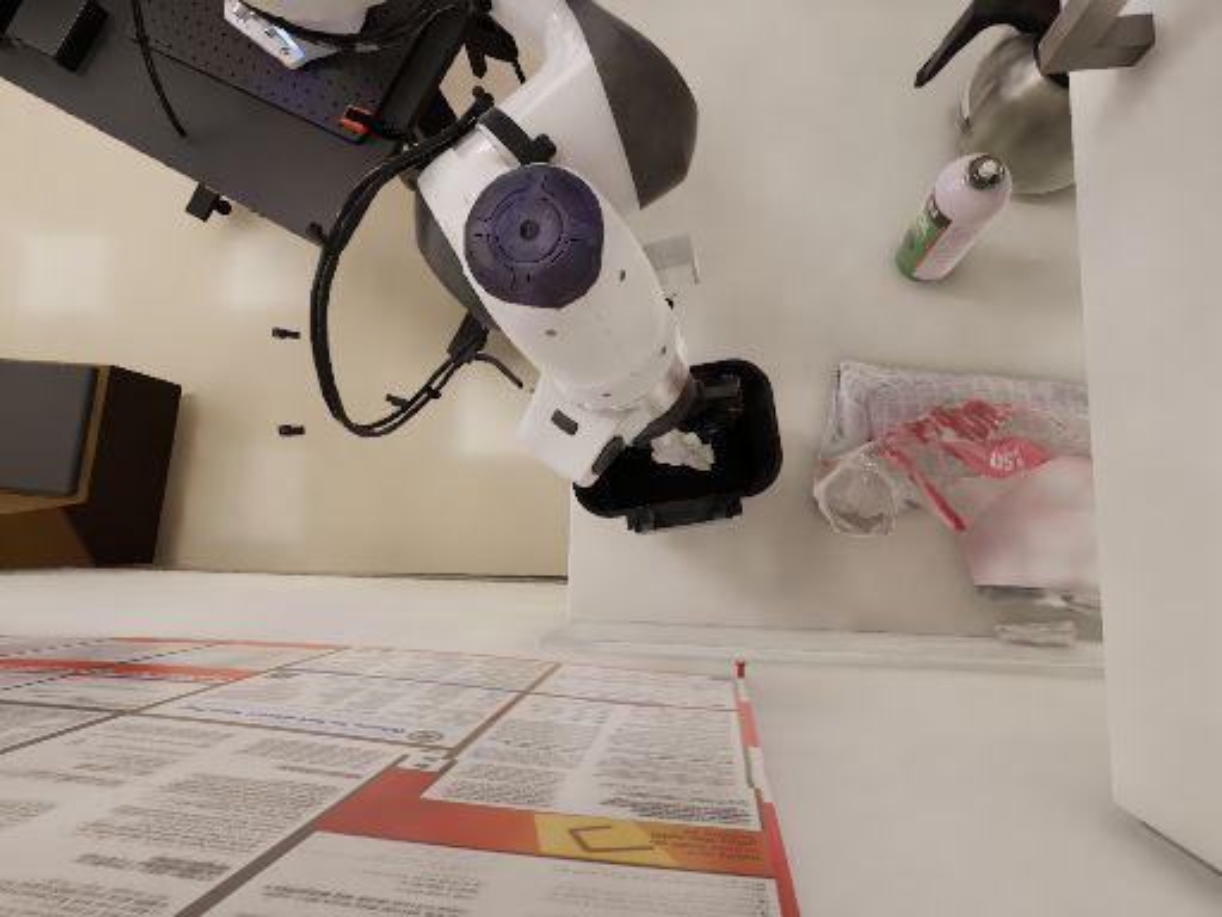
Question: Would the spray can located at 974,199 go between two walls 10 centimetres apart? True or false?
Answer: True

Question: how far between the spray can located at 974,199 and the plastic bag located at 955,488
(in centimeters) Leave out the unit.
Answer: 25.7

